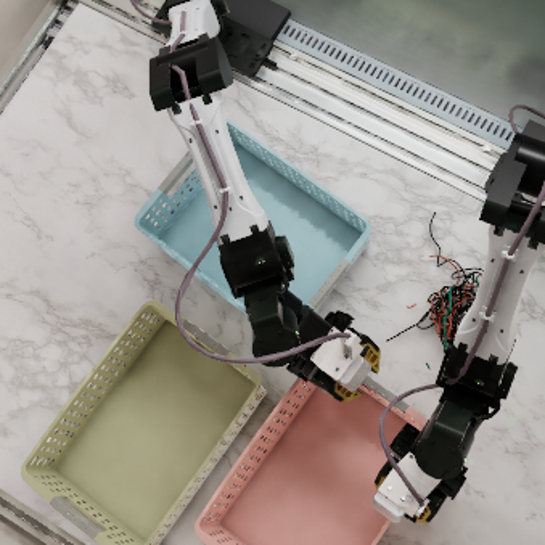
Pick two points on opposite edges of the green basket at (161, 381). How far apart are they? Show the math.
Actual span ≈ 21.8 cm
Edges: (78, 386), (205, 477)
Span in the image = √((205 - 78)² + (477 - 386)²) = 156 px
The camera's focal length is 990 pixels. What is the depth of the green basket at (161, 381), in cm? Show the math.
Distance = focal length · actual span / span in the image = 990 · 21.8 / 156 = 138.3 cm
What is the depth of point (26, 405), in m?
1.47
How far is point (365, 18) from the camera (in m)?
1.61
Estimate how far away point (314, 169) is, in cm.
153.9
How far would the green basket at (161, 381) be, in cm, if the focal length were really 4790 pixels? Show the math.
Distance = focal length · actual span / span in the image = 4790 · 21.8 / 156 = 669.4 cm
